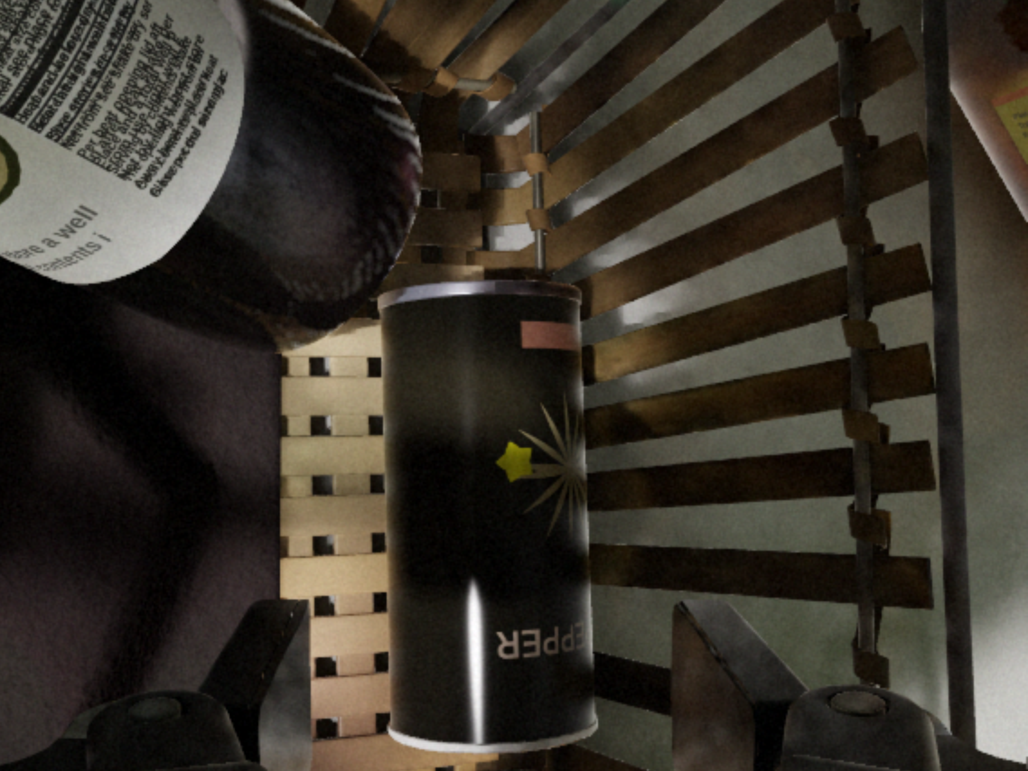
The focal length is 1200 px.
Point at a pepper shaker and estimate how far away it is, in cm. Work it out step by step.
Location: (494, 515)
Opposite edges: (481, 280), (493, 752)
Apparent size = √((493 - 481)² + (752 - 280)²) = 472 px
True size ≈ 8.7 cm
Distance = focal length · true size / apparent size = 1200 · 8.7 / 472 = 22.1 cm
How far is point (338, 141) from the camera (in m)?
0.194
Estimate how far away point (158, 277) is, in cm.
19.0
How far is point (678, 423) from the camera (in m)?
0.235
